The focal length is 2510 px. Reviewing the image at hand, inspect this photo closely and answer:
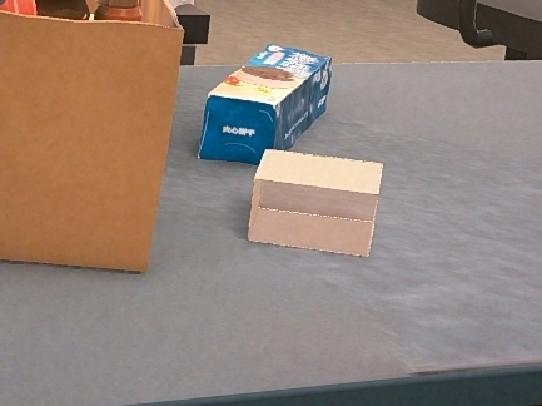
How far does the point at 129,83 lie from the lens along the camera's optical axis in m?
1.525

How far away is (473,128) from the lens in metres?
2.020

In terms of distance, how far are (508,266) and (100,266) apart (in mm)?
284

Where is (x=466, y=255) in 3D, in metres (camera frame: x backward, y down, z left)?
(-1.674, 0.035, -0.130)

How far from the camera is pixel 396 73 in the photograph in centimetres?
218.3

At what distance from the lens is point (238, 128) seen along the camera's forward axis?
5.990 ft

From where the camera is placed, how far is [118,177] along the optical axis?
153.9cm

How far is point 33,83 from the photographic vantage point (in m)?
1.520

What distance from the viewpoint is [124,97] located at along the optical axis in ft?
5.010

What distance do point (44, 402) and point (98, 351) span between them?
0.092 m

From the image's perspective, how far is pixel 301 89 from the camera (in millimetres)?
1902

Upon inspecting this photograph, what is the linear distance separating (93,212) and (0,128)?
3.05 inches

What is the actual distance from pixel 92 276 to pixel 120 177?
63 mm

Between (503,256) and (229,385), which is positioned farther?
(503,256)

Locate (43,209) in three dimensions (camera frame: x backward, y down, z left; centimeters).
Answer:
(-154.0, 0.4, 14.0)

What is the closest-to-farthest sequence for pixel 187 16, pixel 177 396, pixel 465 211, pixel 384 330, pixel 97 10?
pixel 177 396, pixel 384 330, pixel 97 10, pixel 465 211, pixel 187 16

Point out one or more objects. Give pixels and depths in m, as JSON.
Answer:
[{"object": "cookie box", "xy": [273, 77], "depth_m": 1.905}, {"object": "clear plastic box", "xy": [297, 194], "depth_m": 1.636}]

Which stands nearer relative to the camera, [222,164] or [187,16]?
[222,164]
